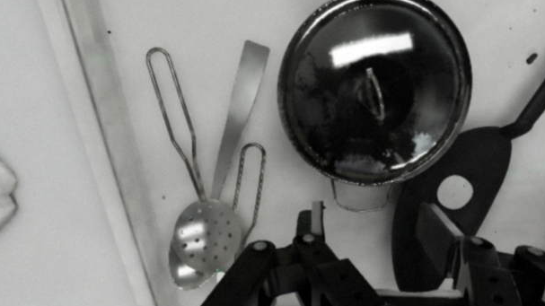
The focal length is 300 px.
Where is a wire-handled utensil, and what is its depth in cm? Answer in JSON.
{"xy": [204, 202], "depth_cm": 21.1}
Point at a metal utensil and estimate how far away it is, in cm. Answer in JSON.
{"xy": [257, 202], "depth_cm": 21.2}
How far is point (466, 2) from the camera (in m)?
0.174
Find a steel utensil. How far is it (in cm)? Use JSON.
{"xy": [241, 107], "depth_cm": 19.1}
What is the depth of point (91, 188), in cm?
21.9
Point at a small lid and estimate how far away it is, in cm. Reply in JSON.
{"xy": [393, 114], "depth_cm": 15.1}
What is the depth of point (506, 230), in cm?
21.9
